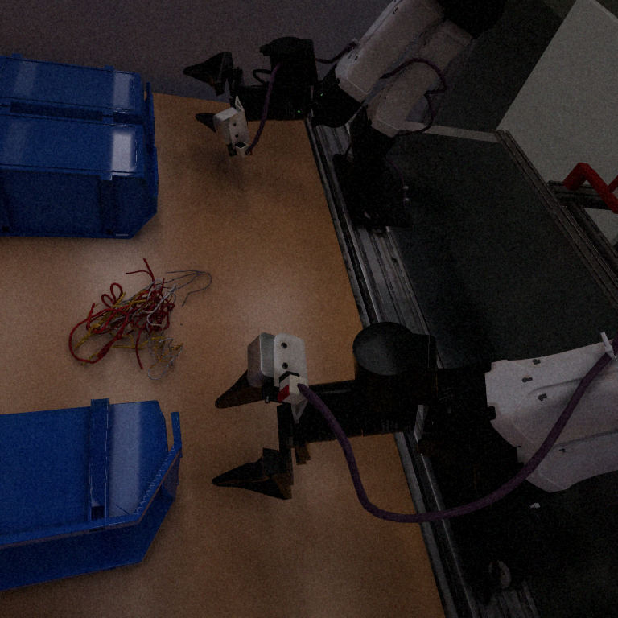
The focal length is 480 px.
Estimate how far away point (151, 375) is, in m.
0.617
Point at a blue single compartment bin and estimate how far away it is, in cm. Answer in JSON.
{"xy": [94, 503], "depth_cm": 37.8}
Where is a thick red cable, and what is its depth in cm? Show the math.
Location: (103, 353)
Endpoints: (77, 360), (116, 309)
Span in the image = sqrt((116 - 77)**2 + (360 - 309)**2) = 64 px
Actual span ~ 8.2 cm
Distance = focal length * actual span / span in the image = 480 * 8.2 / 64 = 61.5 cm
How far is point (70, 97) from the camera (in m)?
0.738
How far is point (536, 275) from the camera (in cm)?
96.1
